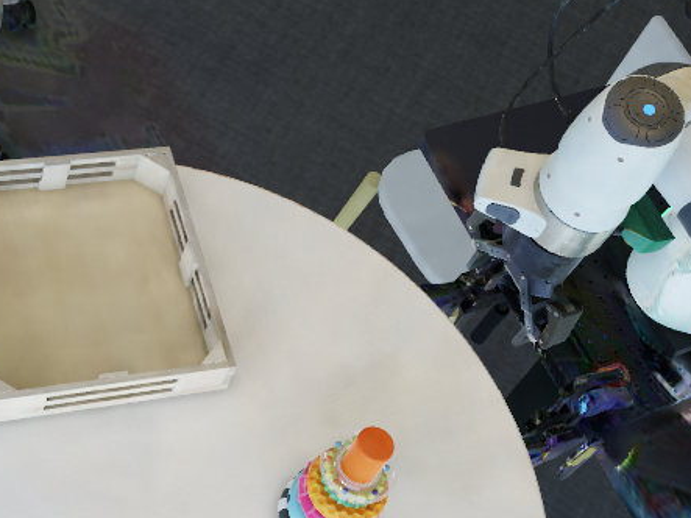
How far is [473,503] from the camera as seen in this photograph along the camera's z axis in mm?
1823

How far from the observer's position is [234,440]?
1.774m

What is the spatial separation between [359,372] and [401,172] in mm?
1033

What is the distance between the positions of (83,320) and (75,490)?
0.676 feet

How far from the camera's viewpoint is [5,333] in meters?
1.755

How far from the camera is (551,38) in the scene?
1.572 metres

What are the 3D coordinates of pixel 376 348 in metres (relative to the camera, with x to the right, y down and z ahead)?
(0.037, 0.107, 1.896)

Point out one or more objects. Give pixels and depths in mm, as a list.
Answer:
- clear ring [357,490]: 1614 mm
- wooden tray [97,292]: 1818 mm
- orange ring [334,509]: 1650 mm

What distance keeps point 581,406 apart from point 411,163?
997 millimetres

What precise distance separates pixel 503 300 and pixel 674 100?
32.12 inches

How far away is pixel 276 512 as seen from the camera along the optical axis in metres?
1.743

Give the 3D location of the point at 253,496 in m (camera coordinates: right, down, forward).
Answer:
(-0.101, 0.260, 1.744)

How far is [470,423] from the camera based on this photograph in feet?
6.164

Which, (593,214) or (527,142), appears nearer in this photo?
(593,214)

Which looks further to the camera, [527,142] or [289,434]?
[527,142]

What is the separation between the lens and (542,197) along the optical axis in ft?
4.666

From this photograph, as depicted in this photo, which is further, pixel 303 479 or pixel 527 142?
pixel 527 142

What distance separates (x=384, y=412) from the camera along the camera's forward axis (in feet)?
6.075
